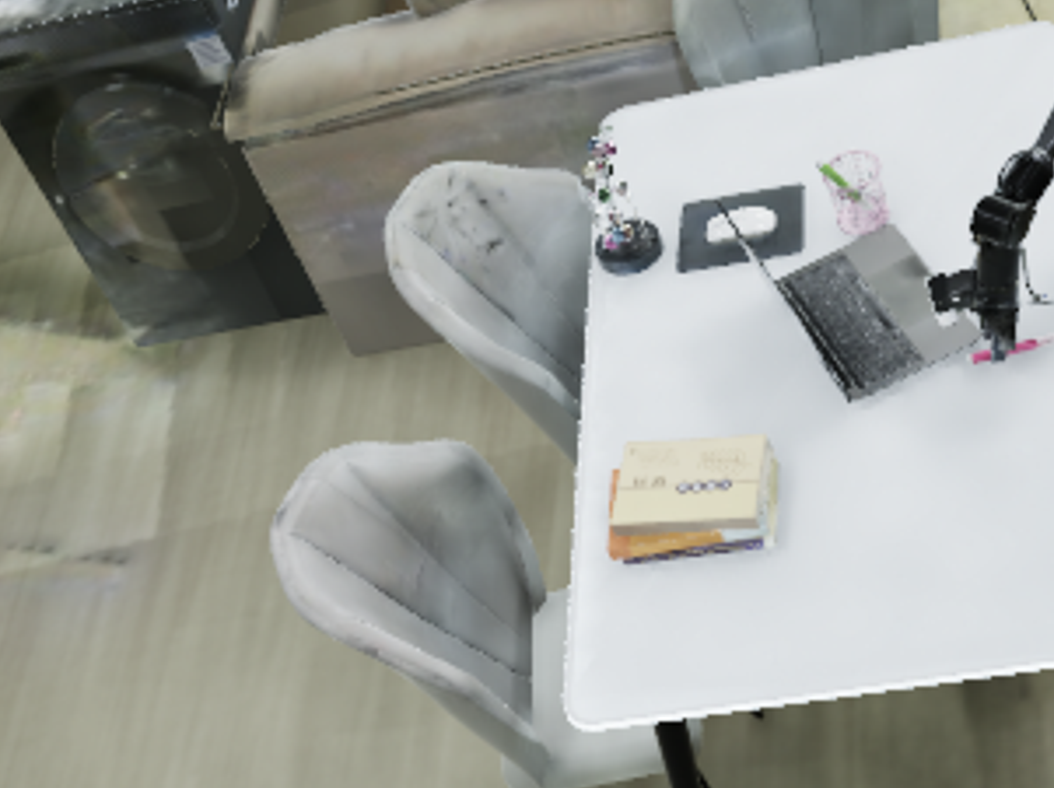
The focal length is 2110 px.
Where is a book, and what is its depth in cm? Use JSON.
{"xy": [614, 551], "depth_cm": 286.9}
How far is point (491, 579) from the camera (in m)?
3.198
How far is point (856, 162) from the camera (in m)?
3.152
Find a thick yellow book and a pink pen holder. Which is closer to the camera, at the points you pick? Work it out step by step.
Thick yellow book: at (719, 488), depth ≈ 284.3 cm
Pink pen holder: at (845, 218), depth ≈ 314.6 cm
Compare the depths: 284.3 < 314.6
Closer to the camera: thick yellow book
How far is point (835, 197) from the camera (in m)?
3.174
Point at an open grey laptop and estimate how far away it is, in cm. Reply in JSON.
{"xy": [884, 344], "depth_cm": 299.5}
